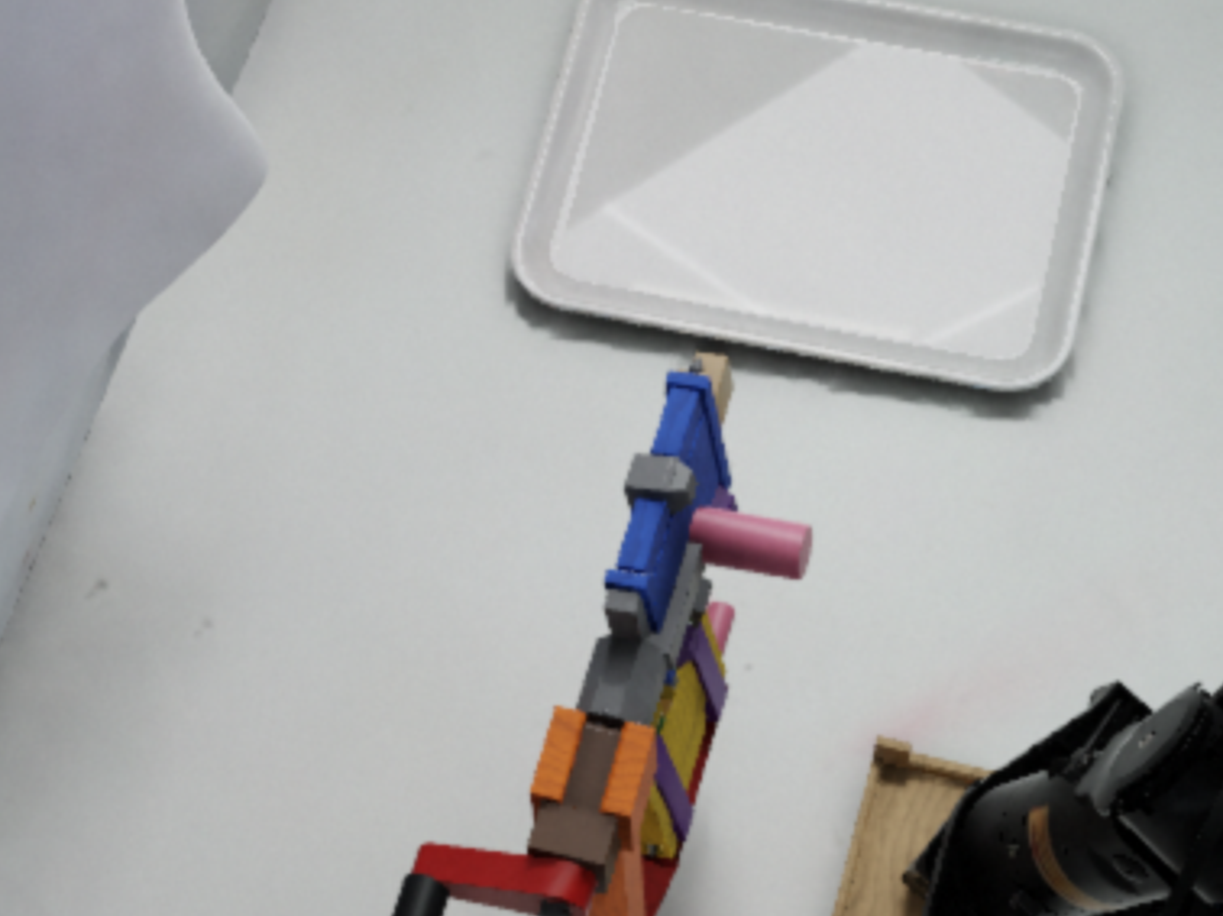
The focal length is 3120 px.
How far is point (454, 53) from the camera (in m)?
1.489
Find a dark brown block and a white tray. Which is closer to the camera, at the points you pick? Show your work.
Dark brown block: pixel (571, 823), depth ~ 100.9 cm
White tray: pixel (907, 224), depth ~ 143.6 cm
Comparison: 100.9 < 143.6
Closer to the camera: dark brown block
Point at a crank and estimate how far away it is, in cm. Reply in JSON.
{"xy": [503, 875], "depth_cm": 101.0}
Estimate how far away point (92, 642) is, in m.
1.378
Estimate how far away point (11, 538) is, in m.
1.355
